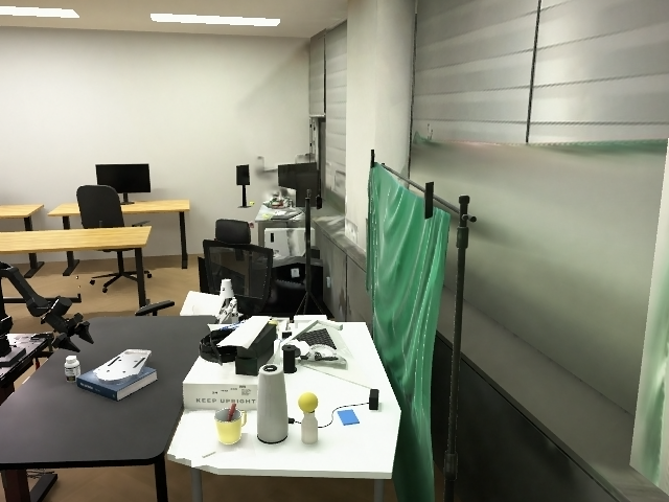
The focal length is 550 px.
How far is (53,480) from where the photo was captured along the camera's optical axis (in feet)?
9.02

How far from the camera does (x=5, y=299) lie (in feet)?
8.95

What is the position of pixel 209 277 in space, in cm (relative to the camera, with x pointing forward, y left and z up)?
(386.3, 88.1, -18.8)

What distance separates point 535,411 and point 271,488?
1403 millimetres

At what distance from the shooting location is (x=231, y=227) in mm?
3595

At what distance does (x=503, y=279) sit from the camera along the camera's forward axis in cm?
281.7

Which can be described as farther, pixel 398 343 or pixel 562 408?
pixel 398 343

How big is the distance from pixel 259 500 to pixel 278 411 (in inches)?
40.60

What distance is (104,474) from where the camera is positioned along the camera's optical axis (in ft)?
9.33

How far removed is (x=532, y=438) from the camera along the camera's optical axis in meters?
2.04

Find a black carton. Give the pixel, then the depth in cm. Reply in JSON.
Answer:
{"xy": [268, 336], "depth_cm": 222.2}

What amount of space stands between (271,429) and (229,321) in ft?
5.09

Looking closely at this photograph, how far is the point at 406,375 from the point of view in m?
2.22

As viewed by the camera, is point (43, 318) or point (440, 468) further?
point (440, 468)

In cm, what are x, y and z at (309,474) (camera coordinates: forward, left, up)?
(177.2, 7.9, -72.2)

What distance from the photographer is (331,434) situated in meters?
1.96

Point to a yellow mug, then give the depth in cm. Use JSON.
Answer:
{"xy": [226, 430], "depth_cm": 187.2}

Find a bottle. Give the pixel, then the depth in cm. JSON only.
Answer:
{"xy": [310, 429], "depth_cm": 188.6}

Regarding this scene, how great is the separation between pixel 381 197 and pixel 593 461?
1.70 meters

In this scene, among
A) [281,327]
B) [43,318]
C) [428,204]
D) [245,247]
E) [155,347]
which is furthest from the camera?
[245,247]
